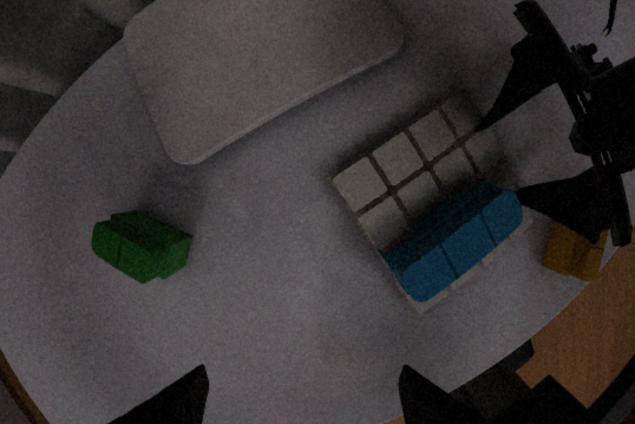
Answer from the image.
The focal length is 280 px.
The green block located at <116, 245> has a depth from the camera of 0.164 m.
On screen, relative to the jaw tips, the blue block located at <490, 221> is higher.
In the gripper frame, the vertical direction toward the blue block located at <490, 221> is up.
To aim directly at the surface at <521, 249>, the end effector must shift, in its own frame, down.
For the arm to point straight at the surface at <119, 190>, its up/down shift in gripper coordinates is 0.037 m up.
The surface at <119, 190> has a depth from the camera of 0.223 m.
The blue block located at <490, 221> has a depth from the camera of 0.146 m.
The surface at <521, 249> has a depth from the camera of 0.205 m.
